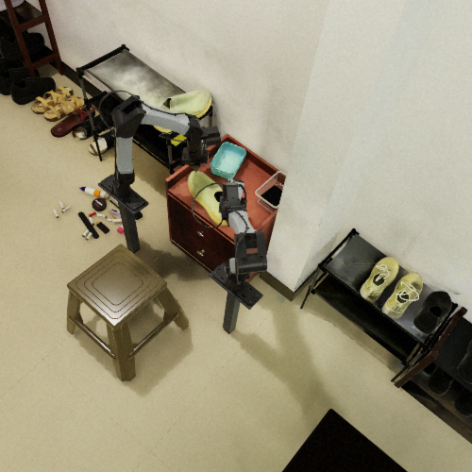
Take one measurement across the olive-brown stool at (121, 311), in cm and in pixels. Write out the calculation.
Actual size ≈ 37.8 cm
Edges: (84, 271), (149, 341)
Size in pixels = √((149 − 84)² + (341 − 271)²) = 96 px
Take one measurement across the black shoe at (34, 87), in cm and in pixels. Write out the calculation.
Actual size ≈ 24.6 cm
Edges: (11, 95), (54, 82)
Size in pixels = √((54 − 11)² + (95 − 82)²) = 45 px
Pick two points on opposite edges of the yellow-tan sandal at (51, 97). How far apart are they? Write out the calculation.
Actual size ≈ 25.4 cm
Edges: (32, 110), (68, 87)
Size in pixels = √((68 − 32)² + (110 − 87)²) = 43 px
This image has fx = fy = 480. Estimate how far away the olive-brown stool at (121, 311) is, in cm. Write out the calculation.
Depth = focal length × actual size / size in pixels = 480 × 37.8 / 96 = 189.0 cm
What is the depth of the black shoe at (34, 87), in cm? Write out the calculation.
Depth = focal length × actual size / size in pixels = 480 × 24.6 / 45 = 262.4 cm
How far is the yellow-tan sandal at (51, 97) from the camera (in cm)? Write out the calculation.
Depth = focal length × actual size / size in pixels = 480 × 25.4 / 43 = 283.5 cm
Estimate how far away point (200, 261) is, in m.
2.33
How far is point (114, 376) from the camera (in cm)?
202.3
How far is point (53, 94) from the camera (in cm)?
268.8
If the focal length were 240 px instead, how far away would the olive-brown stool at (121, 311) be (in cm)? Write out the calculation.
Depth = focal length × actual size / size in pixels = 240 × 37.8 / 96 = 94.5 cm
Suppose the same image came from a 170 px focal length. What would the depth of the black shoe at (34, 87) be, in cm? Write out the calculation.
Depth = focal length × actual size / size in pixels = 170 × 24.6 / 45 = 92.9 cm
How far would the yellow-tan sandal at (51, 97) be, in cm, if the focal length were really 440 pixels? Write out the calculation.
Depth = focal length × actual size / size in pixels = 440 × 25.4 / 43 = 259.9 cm
